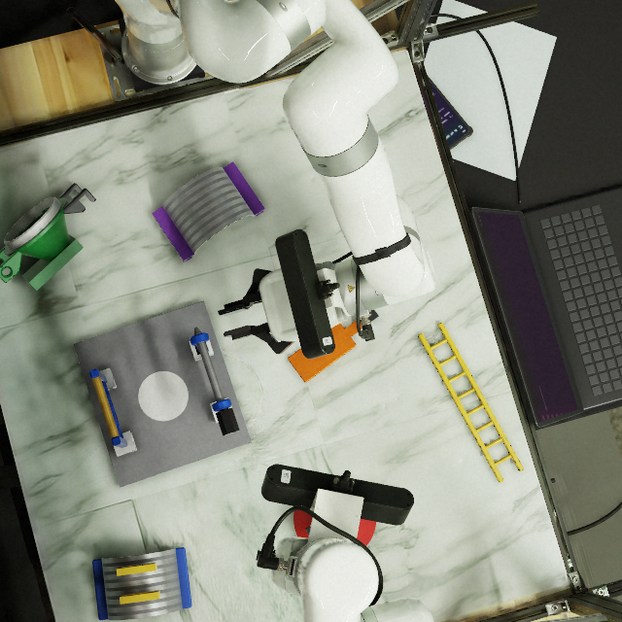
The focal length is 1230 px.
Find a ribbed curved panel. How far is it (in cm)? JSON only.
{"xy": [216, 207], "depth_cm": 185.5}
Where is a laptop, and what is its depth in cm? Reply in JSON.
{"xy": [561, 269], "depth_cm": 213.6}
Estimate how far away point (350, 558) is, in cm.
123.9
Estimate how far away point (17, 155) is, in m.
1.92
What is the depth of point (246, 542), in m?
1.86
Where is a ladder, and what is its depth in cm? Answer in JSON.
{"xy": [504, 439], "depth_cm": 189.2}
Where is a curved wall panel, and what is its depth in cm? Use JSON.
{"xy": [139, 573], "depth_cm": 178.8}
